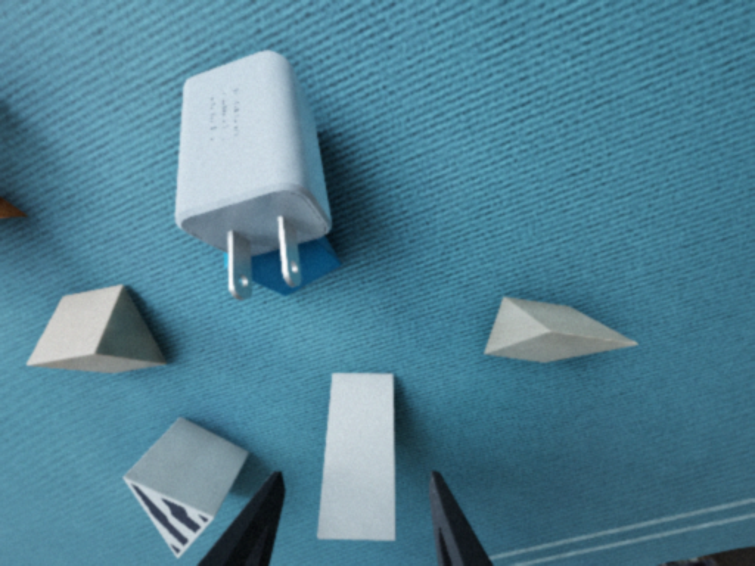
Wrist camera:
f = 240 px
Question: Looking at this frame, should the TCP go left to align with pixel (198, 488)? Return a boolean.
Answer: True

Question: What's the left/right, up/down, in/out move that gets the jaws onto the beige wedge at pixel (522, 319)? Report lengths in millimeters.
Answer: 60 mm right; 68 mm up; 10 mm forward.

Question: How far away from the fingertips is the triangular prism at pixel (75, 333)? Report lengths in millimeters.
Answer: About 124 mm.

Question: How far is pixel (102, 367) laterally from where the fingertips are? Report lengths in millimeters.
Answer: 111 mm left.

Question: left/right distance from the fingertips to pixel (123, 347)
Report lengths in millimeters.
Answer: 94 mm left.

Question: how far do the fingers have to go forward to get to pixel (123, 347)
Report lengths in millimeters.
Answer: About 16 mm.

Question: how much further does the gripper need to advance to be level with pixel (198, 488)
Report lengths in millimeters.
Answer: About 6 mm.

